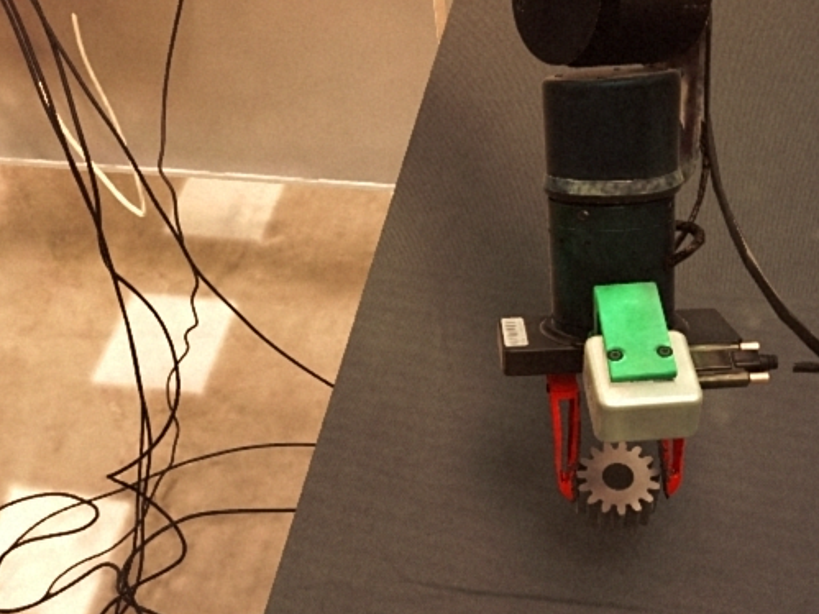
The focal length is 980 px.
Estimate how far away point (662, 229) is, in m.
0.428
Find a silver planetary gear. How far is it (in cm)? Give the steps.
Pixel: (619, 503)
Endpoints: (617, 446), (617, 538)
Size in pixels = 538 − 446 = 92 px
Actual size ≈ 4.6 cm
Depth = focal length × actual size / size in pixels = 980 × 4.6 / 92 = 49.0 cm
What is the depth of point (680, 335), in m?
0.407
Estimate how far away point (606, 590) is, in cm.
52.0
